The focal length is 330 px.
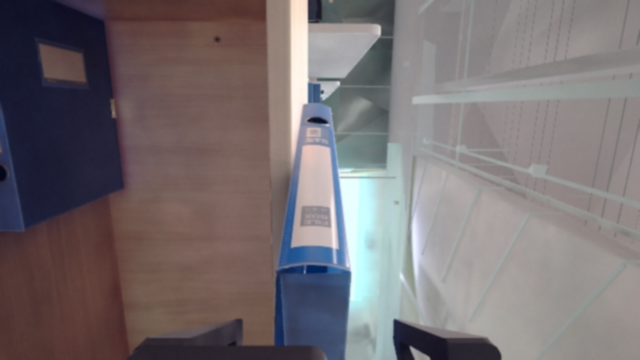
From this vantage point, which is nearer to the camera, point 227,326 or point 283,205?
point 227,326

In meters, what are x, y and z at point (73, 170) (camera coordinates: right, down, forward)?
(-0.393, -0.015, 0.527)

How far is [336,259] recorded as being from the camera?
168 mm

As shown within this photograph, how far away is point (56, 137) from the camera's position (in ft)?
1.614

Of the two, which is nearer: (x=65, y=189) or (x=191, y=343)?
(x=191, y=343)

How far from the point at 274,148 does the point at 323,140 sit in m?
0.071

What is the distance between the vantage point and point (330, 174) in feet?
0.837

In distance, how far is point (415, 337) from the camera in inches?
6.11

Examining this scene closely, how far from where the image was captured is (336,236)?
18.6 cm

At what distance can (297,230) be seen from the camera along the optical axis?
188 mm

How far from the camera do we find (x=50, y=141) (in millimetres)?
481

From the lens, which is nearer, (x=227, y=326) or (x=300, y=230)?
(x=227, y=326)

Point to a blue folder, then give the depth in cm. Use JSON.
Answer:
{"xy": [324, 324], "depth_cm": 18.2}

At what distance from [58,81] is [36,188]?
16.3 cm

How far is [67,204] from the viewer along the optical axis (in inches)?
20.26

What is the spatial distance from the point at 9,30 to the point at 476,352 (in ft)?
1.942

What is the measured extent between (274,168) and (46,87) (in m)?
0.430

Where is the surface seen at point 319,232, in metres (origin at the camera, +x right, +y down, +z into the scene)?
(0.000, 0.029, 0.185)
